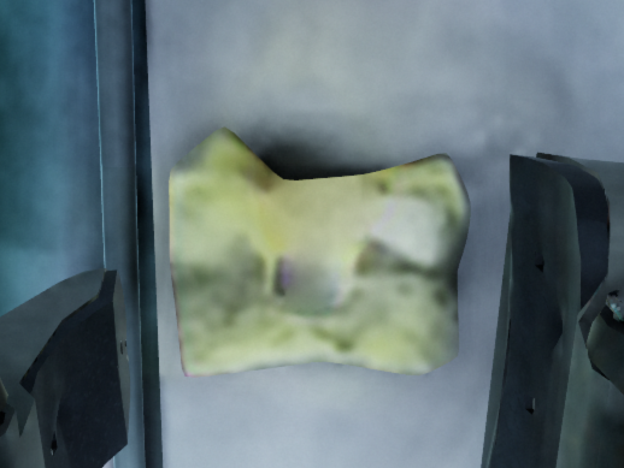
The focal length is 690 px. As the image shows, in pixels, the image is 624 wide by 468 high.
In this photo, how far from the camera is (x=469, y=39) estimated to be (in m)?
0.105

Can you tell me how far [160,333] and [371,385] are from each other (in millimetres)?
37

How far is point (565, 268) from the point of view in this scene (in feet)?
0.226

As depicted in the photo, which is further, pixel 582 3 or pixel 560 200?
pixel 582 3

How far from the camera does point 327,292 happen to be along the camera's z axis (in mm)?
101

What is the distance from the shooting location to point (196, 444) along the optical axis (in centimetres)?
12.1

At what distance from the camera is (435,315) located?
0.103 metres

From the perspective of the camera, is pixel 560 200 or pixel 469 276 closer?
pixel 560 200

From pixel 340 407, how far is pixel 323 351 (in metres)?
0.021

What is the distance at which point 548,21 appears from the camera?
10.5cm

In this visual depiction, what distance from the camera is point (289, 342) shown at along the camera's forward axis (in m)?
0.103

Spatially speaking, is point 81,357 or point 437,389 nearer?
point 81,357

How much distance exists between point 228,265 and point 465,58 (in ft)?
0.158

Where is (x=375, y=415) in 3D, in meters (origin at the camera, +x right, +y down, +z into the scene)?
(0.011, 0.032, 0.121)

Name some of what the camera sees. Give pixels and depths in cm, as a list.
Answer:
- yellow sponge [266,277]: 9.9 cm

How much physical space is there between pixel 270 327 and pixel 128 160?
3.5 cm

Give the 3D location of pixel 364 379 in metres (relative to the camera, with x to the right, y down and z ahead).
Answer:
(0.009, 0.025, 0.119)

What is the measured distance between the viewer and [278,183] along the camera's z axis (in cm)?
10.0
